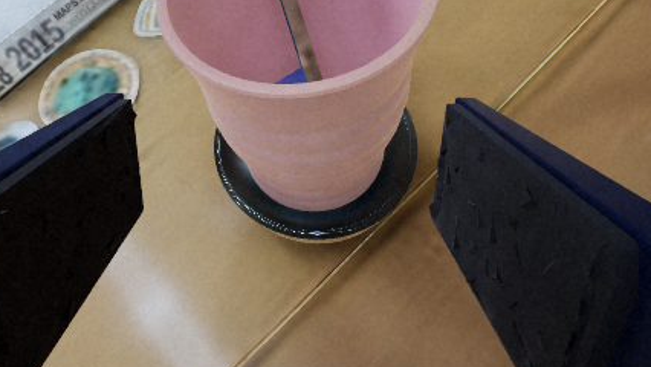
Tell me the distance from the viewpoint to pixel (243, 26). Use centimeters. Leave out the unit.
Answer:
17.0
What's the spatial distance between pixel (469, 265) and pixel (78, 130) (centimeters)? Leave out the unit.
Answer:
6.6
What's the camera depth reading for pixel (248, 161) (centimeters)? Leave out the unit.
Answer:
16.0
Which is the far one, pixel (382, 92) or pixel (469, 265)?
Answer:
pixel (382, 92)
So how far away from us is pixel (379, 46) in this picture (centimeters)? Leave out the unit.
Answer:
17.4
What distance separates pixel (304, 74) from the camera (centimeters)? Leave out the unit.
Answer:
16.7
